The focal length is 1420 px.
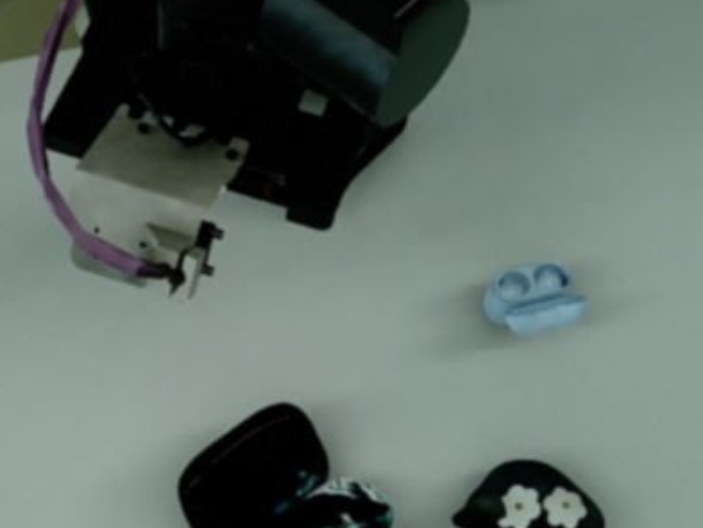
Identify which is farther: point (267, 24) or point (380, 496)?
point (380, 496)

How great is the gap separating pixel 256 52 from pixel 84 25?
47.75 inches

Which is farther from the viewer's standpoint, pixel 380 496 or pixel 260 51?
pixel 380 496

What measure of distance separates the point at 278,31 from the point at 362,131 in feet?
0.38

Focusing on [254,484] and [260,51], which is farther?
[254,484]

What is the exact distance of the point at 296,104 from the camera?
0.62m

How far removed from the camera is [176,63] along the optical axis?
23.14 inches

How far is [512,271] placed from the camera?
2.557 feet

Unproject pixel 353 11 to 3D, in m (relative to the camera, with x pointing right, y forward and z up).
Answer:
(0.001, 0.508, 0.090)

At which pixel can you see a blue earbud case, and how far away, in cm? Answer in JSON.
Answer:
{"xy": [559, 312], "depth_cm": 75.5}

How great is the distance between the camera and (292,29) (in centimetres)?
52.8

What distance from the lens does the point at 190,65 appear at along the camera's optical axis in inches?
22.88

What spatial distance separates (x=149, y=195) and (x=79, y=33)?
1.21m

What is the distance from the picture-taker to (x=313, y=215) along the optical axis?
61.7 centimetres

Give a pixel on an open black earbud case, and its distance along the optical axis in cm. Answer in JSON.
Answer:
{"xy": [233, 509], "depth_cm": 71.1}

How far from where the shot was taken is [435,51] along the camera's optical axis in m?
0.54

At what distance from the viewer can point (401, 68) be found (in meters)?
0.52

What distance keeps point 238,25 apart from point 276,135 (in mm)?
58

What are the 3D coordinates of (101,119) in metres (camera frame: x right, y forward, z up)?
(-0.114, 0.642, 0.066)
